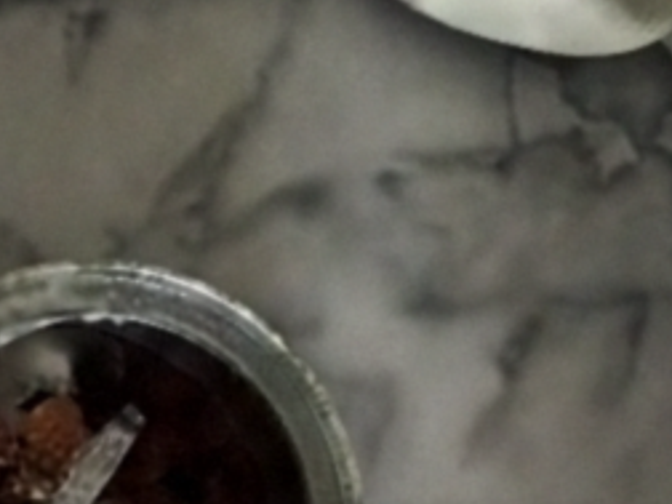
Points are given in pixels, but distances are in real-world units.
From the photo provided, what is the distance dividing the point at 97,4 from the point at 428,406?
0.10m

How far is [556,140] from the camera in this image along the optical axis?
391 mm

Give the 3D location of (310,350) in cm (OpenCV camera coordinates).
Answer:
(-0.5, 1.9, 36.8)

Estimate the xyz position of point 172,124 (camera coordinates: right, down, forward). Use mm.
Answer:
(-33, -25, 369)

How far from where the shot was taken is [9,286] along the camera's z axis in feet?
0.96

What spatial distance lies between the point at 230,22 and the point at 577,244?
85 millimetres

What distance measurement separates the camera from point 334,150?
0.38 m

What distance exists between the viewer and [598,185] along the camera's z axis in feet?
1.29

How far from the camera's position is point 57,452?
0.32 metres

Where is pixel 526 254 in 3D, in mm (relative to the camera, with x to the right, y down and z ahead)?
(39, 1, 385)

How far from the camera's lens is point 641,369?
15.24 inches

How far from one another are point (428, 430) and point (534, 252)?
0.04 m

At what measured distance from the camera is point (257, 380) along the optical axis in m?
0.30

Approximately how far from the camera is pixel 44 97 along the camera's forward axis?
363 millimetres

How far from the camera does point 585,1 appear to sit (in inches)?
14.27
